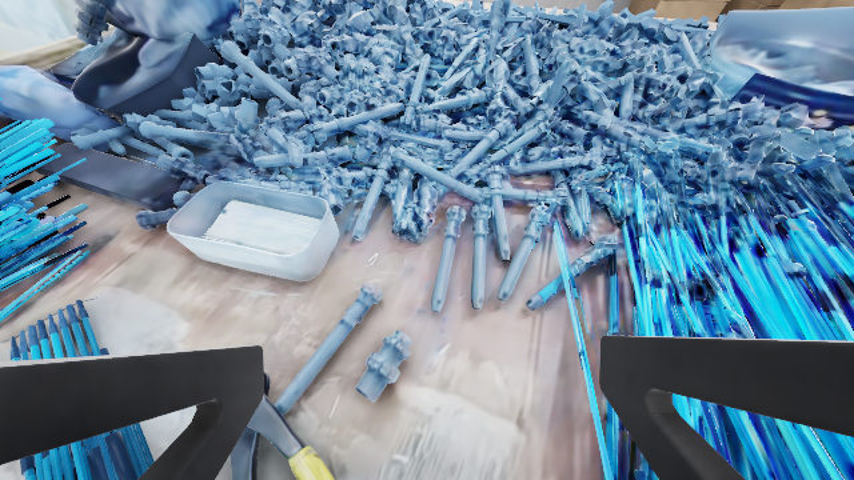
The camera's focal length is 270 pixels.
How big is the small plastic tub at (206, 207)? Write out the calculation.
Real size ~ 12.9 cm
Edges: (176, 212), (336, 244)
Size in pixels = sqrt((336 - 176)**2 + (244 - 212)**2) = 163 px
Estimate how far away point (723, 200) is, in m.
0.216
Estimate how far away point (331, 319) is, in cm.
20.4
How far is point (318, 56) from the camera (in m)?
0.298
